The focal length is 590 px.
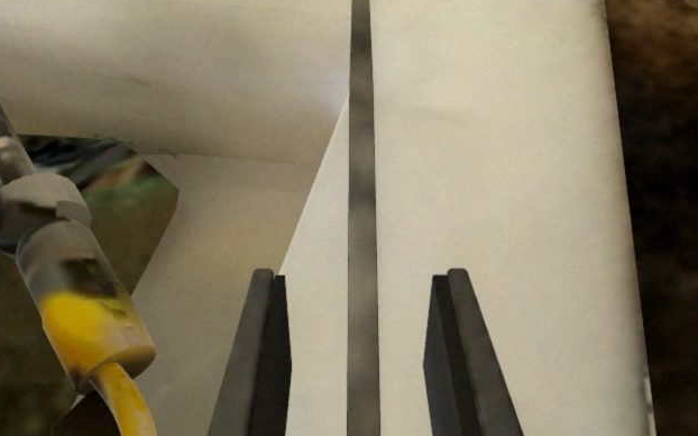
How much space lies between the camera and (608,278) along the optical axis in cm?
16.4

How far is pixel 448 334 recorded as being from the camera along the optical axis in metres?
0.108

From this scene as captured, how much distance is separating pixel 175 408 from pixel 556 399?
0.468 ft

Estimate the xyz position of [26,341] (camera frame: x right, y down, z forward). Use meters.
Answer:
(-0.122, 0.046, 0.222)

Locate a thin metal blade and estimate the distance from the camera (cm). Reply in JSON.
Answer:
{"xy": [364, 341], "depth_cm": 15.0}

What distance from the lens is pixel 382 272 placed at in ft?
0.538

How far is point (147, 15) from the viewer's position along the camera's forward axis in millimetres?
224

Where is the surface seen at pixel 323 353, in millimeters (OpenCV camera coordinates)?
(-7, 35, 152)

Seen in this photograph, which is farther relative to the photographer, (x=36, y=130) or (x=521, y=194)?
(x=36, y=130)

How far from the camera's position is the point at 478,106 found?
196 millimetres

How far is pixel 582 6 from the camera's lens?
221 millimetres

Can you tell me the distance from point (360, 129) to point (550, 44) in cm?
8.0

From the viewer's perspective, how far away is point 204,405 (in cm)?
22.4

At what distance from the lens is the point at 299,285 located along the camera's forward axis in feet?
0.531

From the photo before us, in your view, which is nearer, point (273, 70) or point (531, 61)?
point (531, 61)

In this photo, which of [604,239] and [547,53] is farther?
[547,53]
